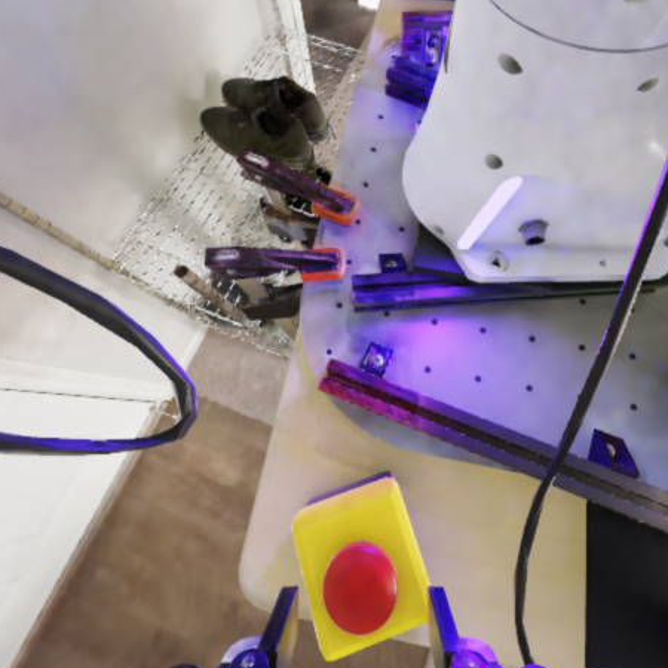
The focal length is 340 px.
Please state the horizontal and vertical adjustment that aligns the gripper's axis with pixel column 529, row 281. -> 12.2 centimeters right; 17.4 centimeters up
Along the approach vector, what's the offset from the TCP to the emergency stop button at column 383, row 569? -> about 1.0 centimeters
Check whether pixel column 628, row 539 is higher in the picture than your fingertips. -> yes
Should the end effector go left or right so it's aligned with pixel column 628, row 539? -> right
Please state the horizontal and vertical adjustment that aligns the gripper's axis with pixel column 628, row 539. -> 18.7 centimeters right; 1.2 centimeters down
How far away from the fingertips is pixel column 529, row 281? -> about 22.5 centimeters
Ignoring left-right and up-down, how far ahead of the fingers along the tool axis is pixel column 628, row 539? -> about 8.8 centimeters
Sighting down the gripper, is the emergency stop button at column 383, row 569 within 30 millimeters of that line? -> yes
